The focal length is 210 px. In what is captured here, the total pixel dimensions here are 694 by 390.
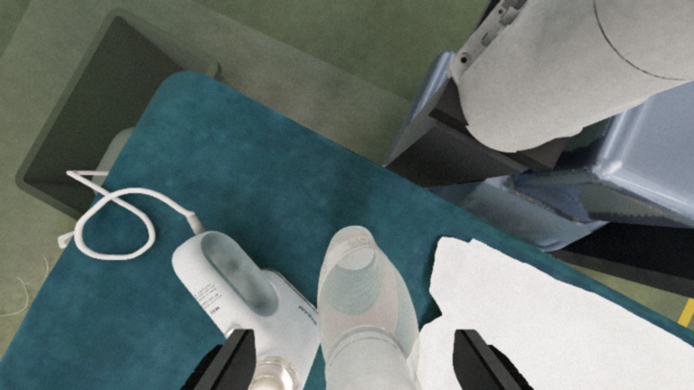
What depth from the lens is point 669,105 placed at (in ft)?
0.93

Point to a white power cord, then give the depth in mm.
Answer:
[80, 224], 257 mm

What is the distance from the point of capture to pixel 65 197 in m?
0.70

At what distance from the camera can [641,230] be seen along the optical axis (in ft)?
1.41

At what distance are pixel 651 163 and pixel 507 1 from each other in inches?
11.41

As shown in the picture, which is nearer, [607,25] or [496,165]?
[607,25]

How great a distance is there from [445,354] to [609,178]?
0.33 meters

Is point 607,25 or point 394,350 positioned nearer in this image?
point 394,350

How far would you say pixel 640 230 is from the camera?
0.43m

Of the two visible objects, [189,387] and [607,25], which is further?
[607,25]

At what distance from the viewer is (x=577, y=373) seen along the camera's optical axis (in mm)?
283

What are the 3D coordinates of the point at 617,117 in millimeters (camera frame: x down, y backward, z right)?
(-108, -296, 379)

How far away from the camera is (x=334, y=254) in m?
0.16

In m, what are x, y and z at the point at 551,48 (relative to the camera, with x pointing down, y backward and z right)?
(-0.116, -0.168, 0.162)

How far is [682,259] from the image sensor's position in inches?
14.34

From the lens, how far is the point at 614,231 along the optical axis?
47.1 cm

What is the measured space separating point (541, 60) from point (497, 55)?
4.5 centimetres

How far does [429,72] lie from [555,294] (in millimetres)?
699
